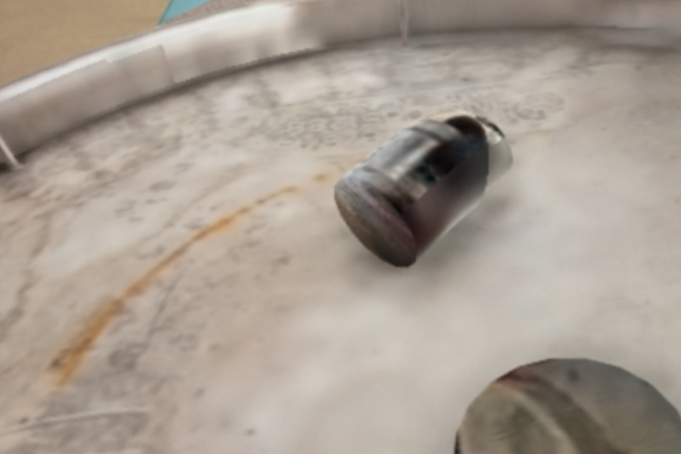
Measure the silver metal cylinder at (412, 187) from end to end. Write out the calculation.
True span ≈ 4.9 cm
Edges: (357, 238), (488, 119)
Span in pixels = √((488 - 357)² + (238 - 119)²) = 177 px
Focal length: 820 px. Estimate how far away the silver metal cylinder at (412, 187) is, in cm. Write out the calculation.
Depth = focal length · true span / span in pixels = 820 · 4.9 / 177 = 22.7 cm
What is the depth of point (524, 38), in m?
0.318
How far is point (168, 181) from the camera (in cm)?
27.0
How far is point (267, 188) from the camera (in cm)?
26.2
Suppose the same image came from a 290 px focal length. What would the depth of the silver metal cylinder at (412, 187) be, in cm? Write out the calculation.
Depth = focal length · true span / span in pixels = 290 · 4.9 / 177 = 8.0 cm
